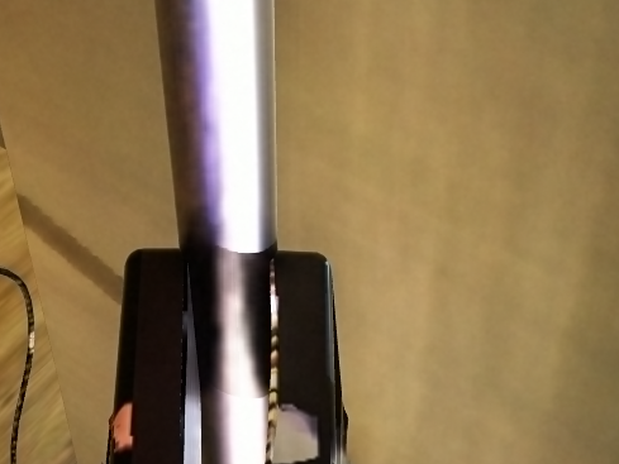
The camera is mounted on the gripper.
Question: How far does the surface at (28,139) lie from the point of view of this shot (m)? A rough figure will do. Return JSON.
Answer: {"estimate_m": 0.19}

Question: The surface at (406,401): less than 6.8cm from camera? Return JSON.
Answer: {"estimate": false}

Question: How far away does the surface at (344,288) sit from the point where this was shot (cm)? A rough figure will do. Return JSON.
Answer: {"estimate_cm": 16}

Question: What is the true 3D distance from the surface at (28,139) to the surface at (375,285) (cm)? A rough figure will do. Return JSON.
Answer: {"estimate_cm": 7}

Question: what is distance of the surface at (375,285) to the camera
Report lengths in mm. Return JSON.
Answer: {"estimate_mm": 153}

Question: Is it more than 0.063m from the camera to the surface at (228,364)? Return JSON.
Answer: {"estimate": true}

